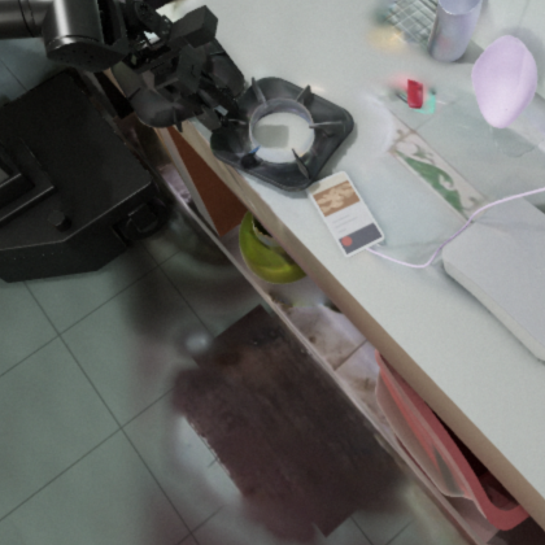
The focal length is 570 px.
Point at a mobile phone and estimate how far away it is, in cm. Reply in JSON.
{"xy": [331, 192], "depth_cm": 105.5}
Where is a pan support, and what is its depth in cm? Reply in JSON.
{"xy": [326, 135], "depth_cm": 108.7}
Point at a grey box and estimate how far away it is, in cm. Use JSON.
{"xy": [515, 266], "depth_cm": 92.4}
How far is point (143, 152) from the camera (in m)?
2.033
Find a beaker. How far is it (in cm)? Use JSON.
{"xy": [458, 12], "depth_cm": 117.9}
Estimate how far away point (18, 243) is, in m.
1.740
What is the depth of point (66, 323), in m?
1.942
